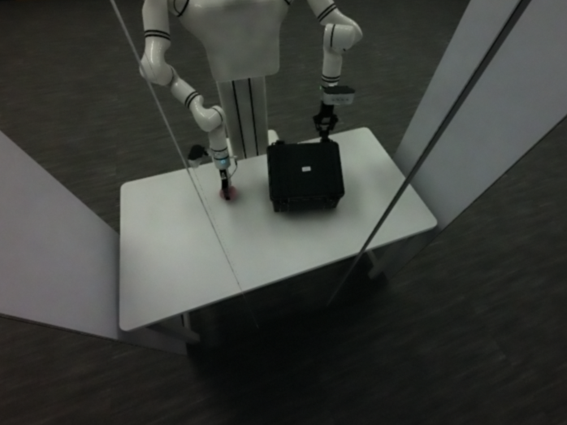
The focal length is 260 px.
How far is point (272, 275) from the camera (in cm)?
90.4
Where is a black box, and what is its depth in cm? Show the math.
Location: (302, 165)
Endpoints: (268, 175), (341, 167)
Apparent size = √((341 − 268)² + (175 − 167)²) = 73 px
True size ≈ 27.3 cm
Depth = focal length × true size ÷ apparent size = 260 × 27.3 ÷ 73 = 97.2 cm
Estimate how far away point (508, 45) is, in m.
0.68
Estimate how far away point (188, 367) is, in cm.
136.8
